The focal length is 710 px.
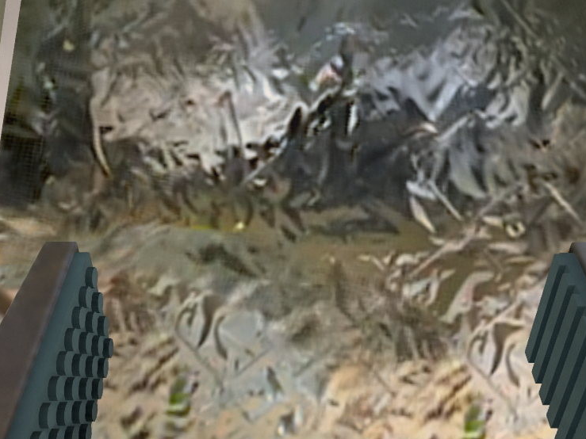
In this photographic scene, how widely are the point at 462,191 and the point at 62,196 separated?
7.02 inches

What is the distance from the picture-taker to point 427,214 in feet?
1.048

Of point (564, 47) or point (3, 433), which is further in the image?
point (564, 47)

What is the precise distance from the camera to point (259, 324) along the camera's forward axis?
313 mm

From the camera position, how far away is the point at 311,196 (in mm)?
319

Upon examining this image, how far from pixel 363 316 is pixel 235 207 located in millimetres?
74

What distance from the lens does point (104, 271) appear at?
313 millimetres

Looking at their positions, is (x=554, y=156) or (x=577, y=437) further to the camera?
(x=554, y=156)

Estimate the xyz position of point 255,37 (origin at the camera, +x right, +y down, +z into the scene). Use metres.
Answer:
(-0.017, -0.083, 0.324)

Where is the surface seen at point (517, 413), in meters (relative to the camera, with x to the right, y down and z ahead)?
(0.098, 0.085, 0.313)

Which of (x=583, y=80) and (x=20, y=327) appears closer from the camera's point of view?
(x=20, y=327)

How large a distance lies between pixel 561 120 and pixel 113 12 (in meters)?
0.209

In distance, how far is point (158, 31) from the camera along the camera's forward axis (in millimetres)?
323

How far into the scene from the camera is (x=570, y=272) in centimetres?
10.3

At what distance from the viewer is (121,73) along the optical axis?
0.321 meters

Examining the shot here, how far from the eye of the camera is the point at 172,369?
0.310m

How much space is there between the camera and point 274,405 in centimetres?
31.0

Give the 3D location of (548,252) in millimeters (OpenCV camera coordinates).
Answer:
(114, 15, 319)

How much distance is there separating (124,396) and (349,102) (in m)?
0.163

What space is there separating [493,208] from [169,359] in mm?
159

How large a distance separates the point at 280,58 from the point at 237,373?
0.142 metres
